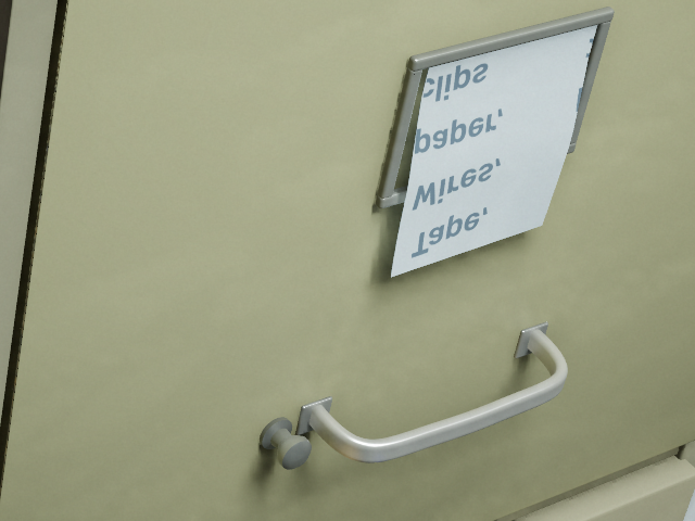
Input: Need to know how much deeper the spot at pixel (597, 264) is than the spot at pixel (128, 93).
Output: 203 mm.
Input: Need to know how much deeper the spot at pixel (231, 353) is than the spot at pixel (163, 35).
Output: 105 mm.
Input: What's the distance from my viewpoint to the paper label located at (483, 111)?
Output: 796 mm.
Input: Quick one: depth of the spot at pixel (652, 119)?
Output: 865 mm.
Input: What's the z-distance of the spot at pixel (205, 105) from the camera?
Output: 718 mm.
